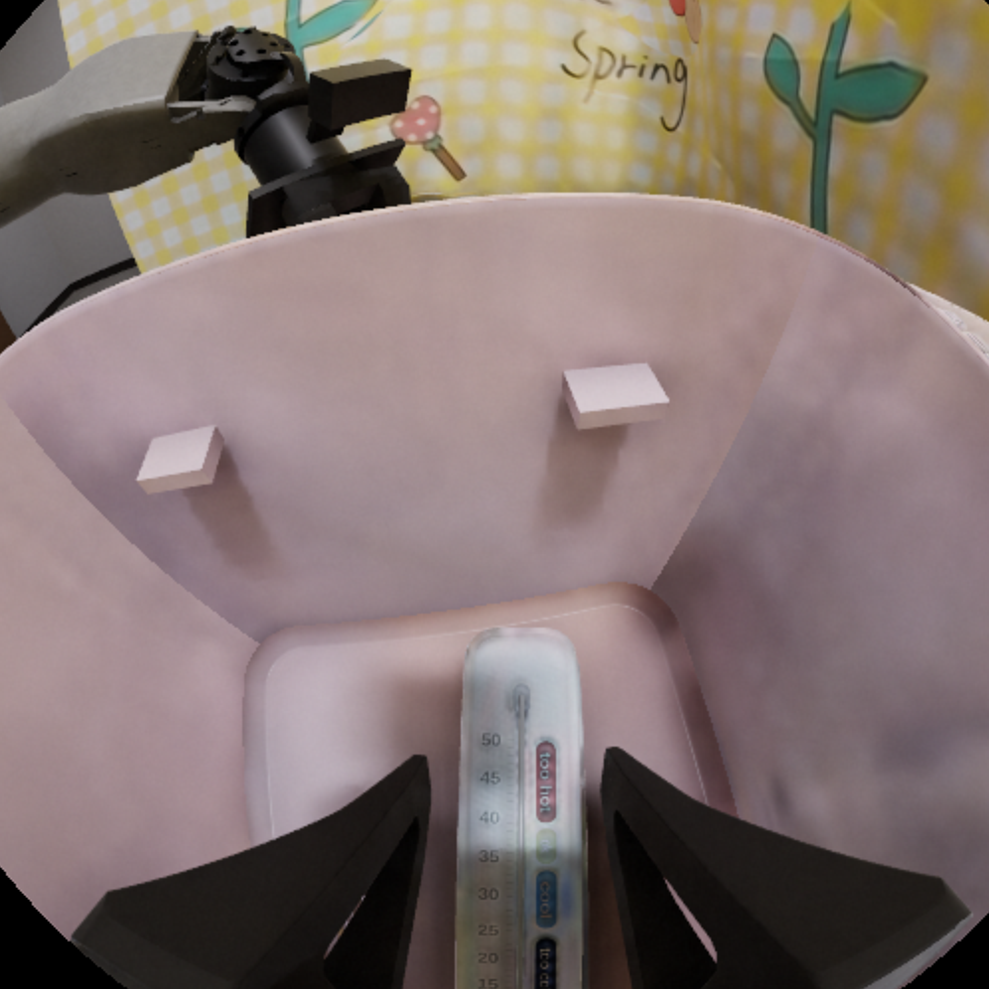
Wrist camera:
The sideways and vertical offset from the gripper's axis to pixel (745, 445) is 4.9 centimeters right and 7.2 centimeters up.
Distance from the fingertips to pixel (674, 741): 6.4 centimeters.
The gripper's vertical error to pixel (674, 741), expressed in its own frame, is 2.1 centimeters down.
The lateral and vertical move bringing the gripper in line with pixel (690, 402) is 3.6 centimeters right and 8.1 centimeters up.
